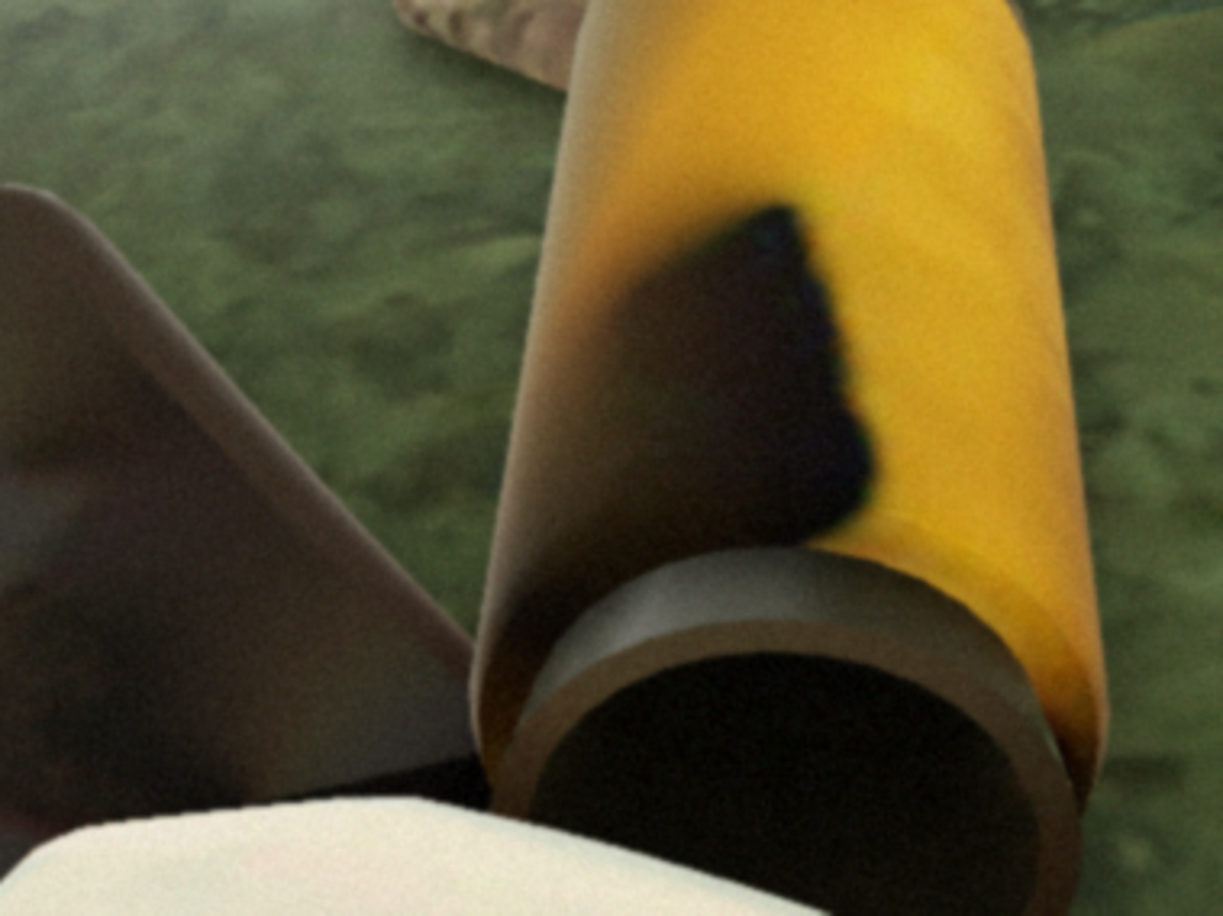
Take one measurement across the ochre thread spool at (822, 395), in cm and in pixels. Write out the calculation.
Actual size ≈ 4.7 cm
Opposite edges: (525, 346), (1077, 438)
Apparent size = √((1077 - 525)² + (438 - 346)²) = 560 px
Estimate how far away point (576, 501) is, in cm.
21.6
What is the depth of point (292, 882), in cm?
18.8
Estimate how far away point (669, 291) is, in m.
0.233
